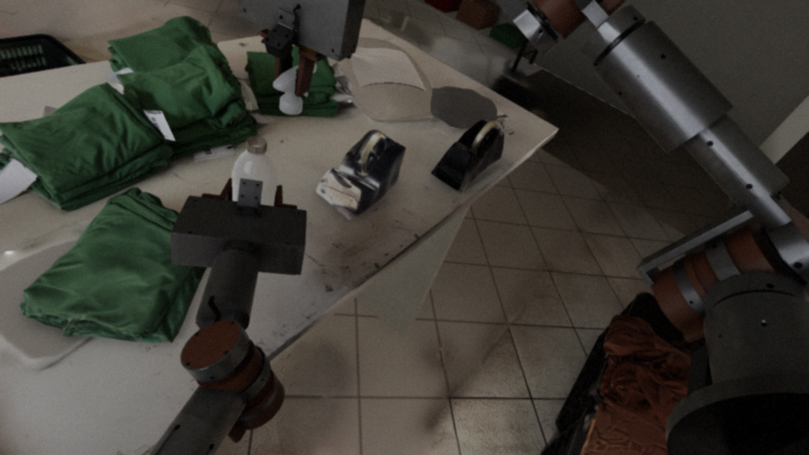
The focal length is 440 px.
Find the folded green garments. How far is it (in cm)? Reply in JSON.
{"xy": [192, 95], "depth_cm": 78.1}
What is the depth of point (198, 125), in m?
0.794
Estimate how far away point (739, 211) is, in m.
0.464
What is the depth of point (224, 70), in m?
0.839
